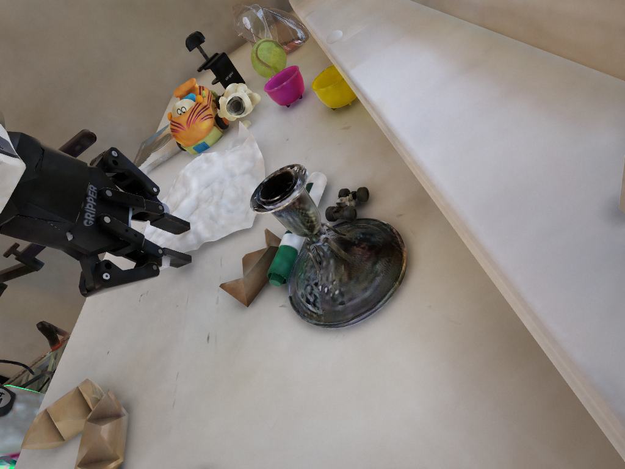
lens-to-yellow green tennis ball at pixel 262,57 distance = 586 millimetres.
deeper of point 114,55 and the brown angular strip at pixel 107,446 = Point 114,55.
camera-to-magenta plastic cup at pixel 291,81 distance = 479 millimetres.
